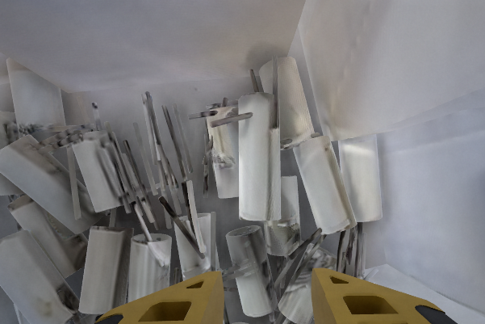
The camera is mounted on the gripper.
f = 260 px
the surface at 435,163 left or right of hand:
Right.
end effector tip to the white cylindrical tube at 262,105 distance:
3.0 inches.
in-plane offset from the gripper axis to the surface at 282,95:
Right: 0.3 inches and up: 2.0 inches.
forward distance from the gripper tips along the tool axis to the surface at 282,95:
2.8 inches.
